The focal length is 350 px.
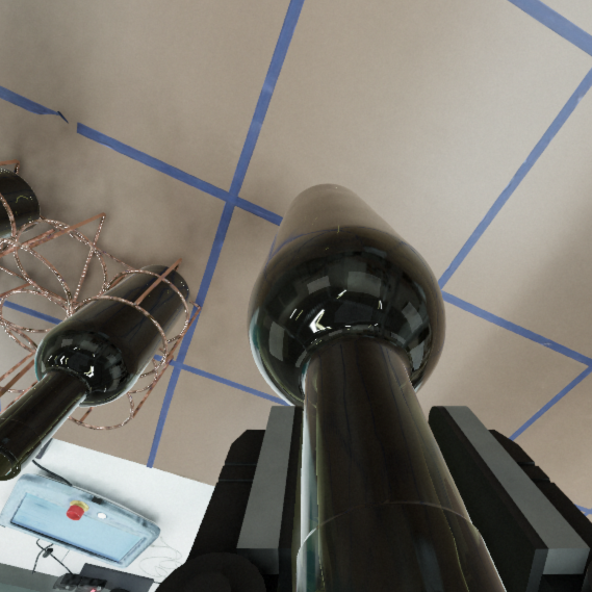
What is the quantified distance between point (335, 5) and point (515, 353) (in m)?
0.41

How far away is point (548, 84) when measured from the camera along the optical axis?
0.30 metres

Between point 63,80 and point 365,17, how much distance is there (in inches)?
10.53

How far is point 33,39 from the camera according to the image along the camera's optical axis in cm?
32.8

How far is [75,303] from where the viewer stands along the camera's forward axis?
37.2cm

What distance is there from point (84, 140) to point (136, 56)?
0.308 ft

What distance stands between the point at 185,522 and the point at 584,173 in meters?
0.97

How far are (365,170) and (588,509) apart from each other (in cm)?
68.7

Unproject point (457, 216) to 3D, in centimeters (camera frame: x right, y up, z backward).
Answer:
(16.7, 7.8, -35.8)

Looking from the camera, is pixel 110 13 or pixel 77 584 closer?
pixel 110 13

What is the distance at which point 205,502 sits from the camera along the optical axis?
755 millimetres

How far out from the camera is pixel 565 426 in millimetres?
469

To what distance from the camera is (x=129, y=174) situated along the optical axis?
370mm

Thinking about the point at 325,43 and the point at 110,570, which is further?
the point at 110,570

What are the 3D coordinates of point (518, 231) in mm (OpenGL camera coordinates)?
(233, 64, -358)

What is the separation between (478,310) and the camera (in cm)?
40.1

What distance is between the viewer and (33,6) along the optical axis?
31.8 centimetres

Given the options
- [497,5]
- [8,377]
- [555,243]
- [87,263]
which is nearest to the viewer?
[497,5]

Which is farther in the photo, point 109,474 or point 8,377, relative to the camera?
point 109,474

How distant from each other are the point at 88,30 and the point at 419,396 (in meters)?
0.52

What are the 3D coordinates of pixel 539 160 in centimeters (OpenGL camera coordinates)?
(23.1, 12.5, -32.8)

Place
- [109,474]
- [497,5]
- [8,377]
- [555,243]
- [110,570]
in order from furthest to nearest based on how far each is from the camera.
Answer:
[110,570] > [109,474] > [8,377] > [555,243] > [497,5]

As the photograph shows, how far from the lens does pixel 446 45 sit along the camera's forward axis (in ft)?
0.98
